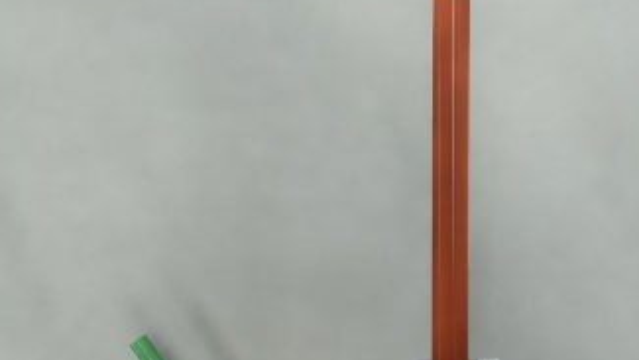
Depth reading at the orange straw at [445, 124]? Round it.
13 cm
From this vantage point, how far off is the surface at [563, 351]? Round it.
23 cm
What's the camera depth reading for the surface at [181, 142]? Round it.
30 cm
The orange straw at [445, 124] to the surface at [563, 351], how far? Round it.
13 cm
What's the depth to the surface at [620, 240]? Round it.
21 cm
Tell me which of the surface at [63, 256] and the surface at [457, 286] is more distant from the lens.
the surface at [63, 256]
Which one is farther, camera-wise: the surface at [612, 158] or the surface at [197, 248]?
the surface at [197, 248]
